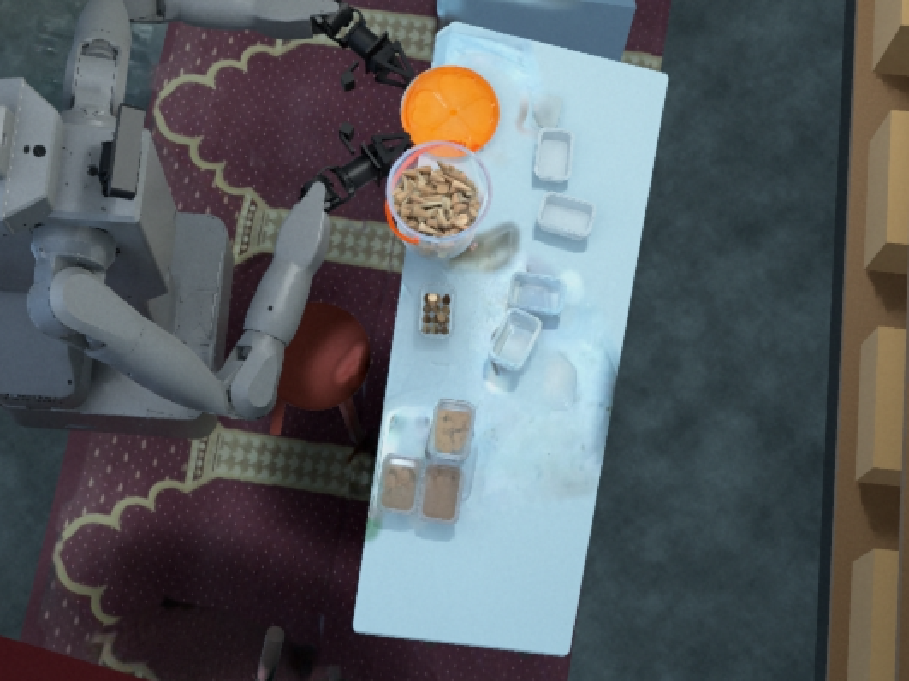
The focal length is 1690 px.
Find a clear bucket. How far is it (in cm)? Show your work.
Pixel: (415, 240)
Edges: (399, 236), (478, 157)
Size in pixels = sqrt((478 - 399)**2 + (236 - 157)**2) = 112 px
Real size ~ 21.8 cm
Distance = focal length * real size / size in pixels = 1690 * 21.8 / 112 = 328.9 cm
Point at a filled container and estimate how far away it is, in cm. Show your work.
Pixel: (456, 413)
Edges: (447, 458), (456, 400)
Size in pixels = sqrt((456 - 447)**2 + (458 - 400)**2) = 59 px
Real size ~ 11.6 cm
Distance = focal length * real size / size in pixels = 1690 * 11.6 / 59 = 332.3 cm
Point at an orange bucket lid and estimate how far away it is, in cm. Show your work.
Pixel: (445, 117)
Edges: (401, 100), (499, 112)
Size in pixels = sqrt((499 - 401)**2 + (112 - 100)**2) = 99 px
Real size ~ 20.5 cm
Distance = focal length * real size / size in pixels = 1690 * 20.5 / 99 = 349.9 cm
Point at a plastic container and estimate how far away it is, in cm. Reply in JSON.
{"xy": [553, 163], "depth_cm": 349.1}
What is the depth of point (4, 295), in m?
3.673
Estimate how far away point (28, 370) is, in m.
3.722
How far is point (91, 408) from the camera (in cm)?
383.6
